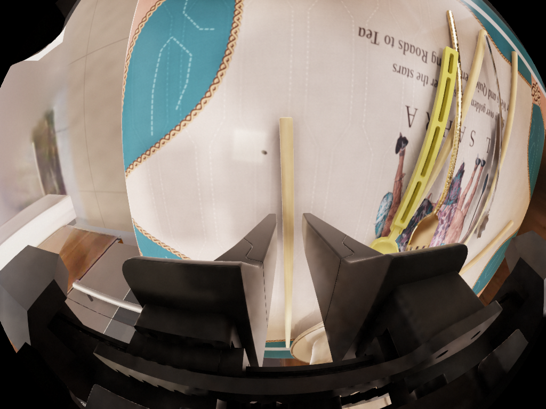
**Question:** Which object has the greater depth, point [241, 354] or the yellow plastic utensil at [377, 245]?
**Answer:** The yellow plastic utensil at [377, 245].

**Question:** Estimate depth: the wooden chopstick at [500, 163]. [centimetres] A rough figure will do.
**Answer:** 9 cm.

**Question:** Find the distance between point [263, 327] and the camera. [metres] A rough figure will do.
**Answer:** 0.06 m.

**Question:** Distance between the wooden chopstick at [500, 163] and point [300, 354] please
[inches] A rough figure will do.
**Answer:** 10 in.

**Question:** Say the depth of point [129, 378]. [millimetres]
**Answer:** 27 mm.

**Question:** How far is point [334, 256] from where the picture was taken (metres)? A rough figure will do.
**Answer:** 0.06 m.

